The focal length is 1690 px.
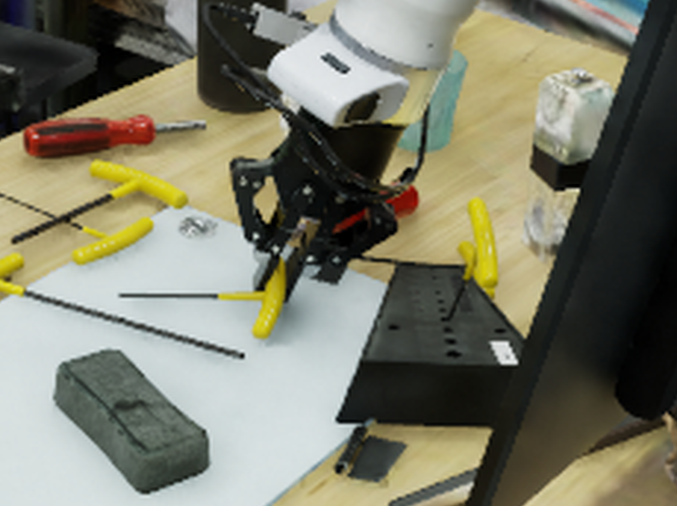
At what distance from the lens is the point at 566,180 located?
1.32m

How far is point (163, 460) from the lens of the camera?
42.24 inches

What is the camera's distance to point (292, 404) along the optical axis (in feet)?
3.84

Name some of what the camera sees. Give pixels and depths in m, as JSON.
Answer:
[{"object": "yellow wrench", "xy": [269, 313], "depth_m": 1.237}, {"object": "dark grey eraser", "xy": [116, 407], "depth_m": 1.113}]

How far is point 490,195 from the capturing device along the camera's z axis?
146.5 centimetres

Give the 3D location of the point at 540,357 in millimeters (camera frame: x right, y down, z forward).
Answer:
(102, 53, 853)

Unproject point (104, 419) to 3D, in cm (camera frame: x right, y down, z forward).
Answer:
(-15.1, 10.8, 110.7)

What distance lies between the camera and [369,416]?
115.3 cm

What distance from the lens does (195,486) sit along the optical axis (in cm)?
108.8

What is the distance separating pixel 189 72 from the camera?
1.66 m

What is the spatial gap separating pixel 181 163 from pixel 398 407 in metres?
0.42

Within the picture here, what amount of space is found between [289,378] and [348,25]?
0.25 meters

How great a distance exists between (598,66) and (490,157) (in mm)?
259

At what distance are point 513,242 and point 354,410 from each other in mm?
301

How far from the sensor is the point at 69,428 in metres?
1.14
